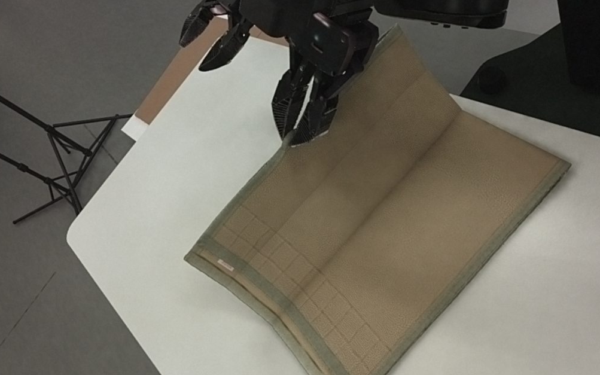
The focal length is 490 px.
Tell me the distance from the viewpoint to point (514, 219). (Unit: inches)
23.1 inches
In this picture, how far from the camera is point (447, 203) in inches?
25.2 inches
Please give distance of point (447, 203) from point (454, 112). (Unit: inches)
5.4 inches
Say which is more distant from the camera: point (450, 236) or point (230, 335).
Point (230, 335)
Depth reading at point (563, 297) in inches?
20.8 inches
